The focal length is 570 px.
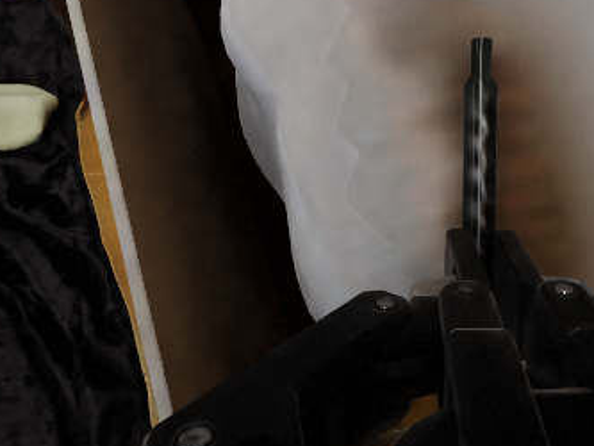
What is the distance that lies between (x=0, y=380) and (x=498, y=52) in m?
0.459

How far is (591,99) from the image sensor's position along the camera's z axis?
0.173 metres

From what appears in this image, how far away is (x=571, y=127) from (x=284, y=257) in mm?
335

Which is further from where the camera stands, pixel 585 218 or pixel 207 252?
pixel 207 252

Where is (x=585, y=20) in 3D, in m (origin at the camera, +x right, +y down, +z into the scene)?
(0.095, -0.067, 0.176)

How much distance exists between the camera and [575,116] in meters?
0.170

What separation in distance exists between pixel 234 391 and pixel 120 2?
0.210 metres

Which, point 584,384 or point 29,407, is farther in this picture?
point 29,407

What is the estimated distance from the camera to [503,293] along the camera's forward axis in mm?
147

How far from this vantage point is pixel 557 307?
112mm

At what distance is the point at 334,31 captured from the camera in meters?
0.171

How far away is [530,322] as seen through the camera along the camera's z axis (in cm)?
12.5

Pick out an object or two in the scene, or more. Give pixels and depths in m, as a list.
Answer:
- dark spiral rod (475,186): 0.158 m

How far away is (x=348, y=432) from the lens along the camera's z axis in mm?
117

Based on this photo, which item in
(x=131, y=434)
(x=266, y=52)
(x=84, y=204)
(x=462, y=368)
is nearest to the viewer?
(x=462, y=368)

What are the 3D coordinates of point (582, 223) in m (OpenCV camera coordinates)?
(0.089, 0.000, 0.168)

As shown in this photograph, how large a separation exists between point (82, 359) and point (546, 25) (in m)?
0.432

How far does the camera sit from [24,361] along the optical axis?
487 millimetres
